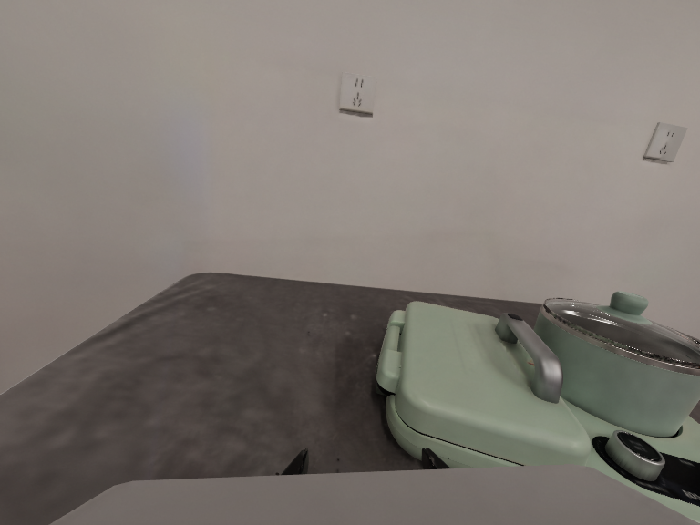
### How far away from the viewer does the clear lid at (x=629, y=329) sit? Give it in millimetres. Format: JSON
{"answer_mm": 282}

### How far from the point at (x=416, y=509) is the clear lid at (x=629, y=329)? Give it in millimetres. Format: JSON
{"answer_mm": 403}

### what is distance of the point at (x=29, y=101) to the camera
Give it in millimetres. Format: JSON
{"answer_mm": 568}

### Which of these two is further from the camera: the point at (x=213, y=334), the point at (x=416, y=509)? Format: JSON
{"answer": "point at (x=213, y=334)"}

### How far off is the point at (x=99, y=463) from whoever took this picture? Give it in millimetres. Format: JSON
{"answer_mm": 227}

### If I'm looking through this camera, how far away is the point at (x=409, y=480)? Give it in millimetres. Format: JSON
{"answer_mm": 30}

